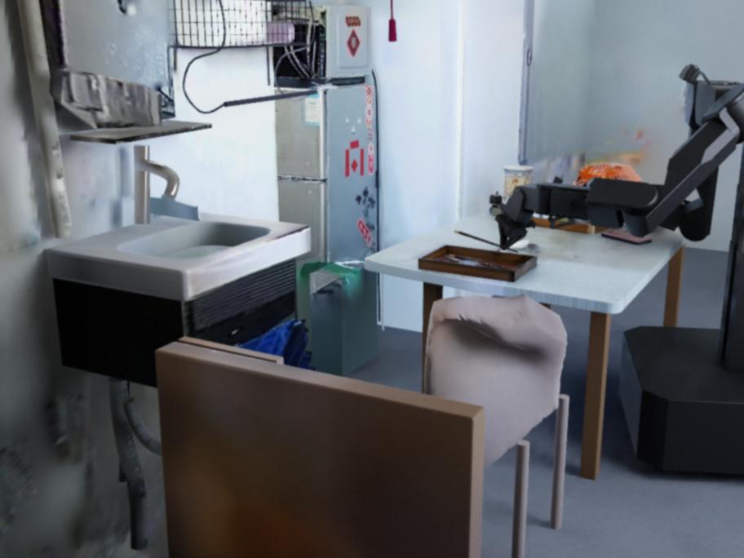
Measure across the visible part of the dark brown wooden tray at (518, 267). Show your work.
True size ≈ 30.1 cm
Opposite edges: (422, 256), (530, 270)
Size in the image = √((530 − 422)² + (270 − 256)²) = 109 px
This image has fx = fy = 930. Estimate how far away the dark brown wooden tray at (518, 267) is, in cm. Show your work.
Depth = focal length × true size / size in the image = 930 × 30.1 / 109 = 256.8 cm
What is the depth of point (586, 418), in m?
2.51
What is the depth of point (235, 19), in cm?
204.9
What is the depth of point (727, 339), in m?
2.68
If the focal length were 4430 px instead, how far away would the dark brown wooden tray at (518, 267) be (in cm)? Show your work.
Depth = focal length × true size / size in the image = 4430 × 30.1 / 109 = 1223.3 cm
